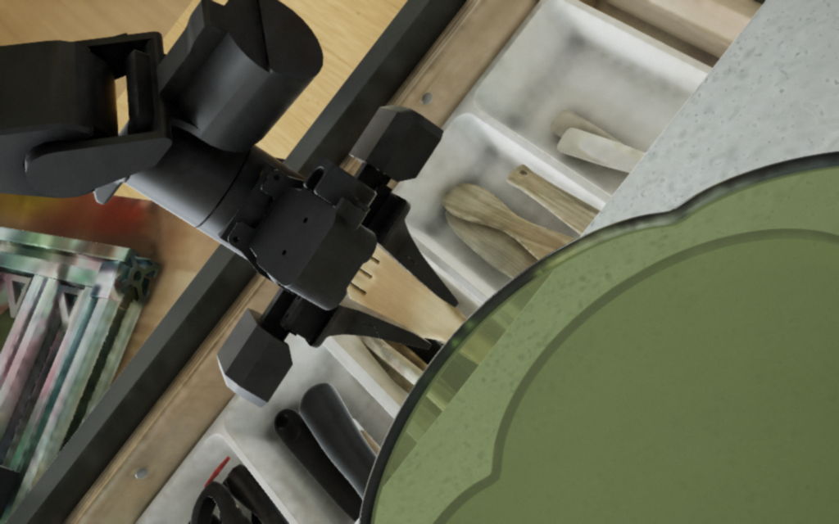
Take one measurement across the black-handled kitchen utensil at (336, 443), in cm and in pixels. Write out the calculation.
Actual span ≈ 2.7 cm
Endpoints: (324, 451), (358, 429)
Span in pixels = sqrt((358 - 324)^2 + (451 - 429)^2) = 40 px
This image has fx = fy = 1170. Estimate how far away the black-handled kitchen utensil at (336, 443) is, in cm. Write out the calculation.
Distance from the camera = focal length * actual span / span in pixels = 1170 * 2.7 / 40 = 79.0 cm
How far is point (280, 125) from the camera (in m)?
2.164
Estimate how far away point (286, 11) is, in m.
0.605
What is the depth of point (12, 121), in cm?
56.8
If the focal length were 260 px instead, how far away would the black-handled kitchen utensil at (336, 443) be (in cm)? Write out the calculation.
Distance from the camera = focal length * actual span / span in pixels = 260 * 2.7 / 40 = 17.6 cm
